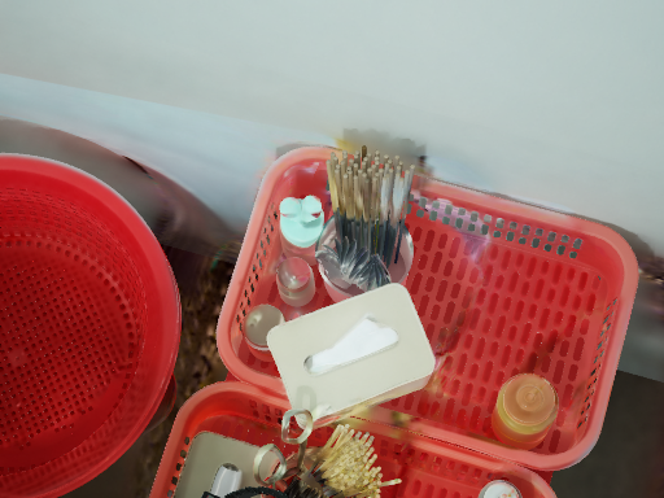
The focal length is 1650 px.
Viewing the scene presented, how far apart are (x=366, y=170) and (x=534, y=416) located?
1.104 ft

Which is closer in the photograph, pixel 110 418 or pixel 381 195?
pixel 381 195

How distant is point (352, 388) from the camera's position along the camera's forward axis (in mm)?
1853

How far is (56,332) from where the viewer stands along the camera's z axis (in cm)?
226.9

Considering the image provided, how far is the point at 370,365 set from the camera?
1.860 m

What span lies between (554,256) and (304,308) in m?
0.320

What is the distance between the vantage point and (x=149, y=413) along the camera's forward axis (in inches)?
82.25

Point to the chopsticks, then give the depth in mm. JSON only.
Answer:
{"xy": [345, 470], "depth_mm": 1767}

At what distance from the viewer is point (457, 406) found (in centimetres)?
202.6

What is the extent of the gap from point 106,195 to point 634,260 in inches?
27.20

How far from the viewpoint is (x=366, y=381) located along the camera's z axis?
1855 millimetres

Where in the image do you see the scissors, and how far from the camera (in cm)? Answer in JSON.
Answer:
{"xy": [297, 471], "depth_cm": 187.2}

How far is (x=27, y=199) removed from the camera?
2.223m

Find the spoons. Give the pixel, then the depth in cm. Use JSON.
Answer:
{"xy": [362, 275], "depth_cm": 189.8}

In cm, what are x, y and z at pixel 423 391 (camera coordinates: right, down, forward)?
(11.3, 17.5, 203.2)

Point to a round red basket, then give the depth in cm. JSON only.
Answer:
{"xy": [104, 441], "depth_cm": 205.4}

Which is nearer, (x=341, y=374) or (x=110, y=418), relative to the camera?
(x=341, y=374)

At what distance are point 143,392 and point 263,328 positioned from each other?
210 mm

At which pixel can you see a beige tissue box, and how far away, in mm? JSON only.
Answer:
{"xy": [311, 335], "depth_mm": 1872}

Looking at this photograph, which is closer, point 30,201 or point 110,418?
point 110,418

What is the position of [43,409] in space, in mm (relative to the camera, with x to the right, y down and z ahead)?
(-392, 217, 2238)

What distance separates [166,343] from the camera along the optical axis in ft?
6.867
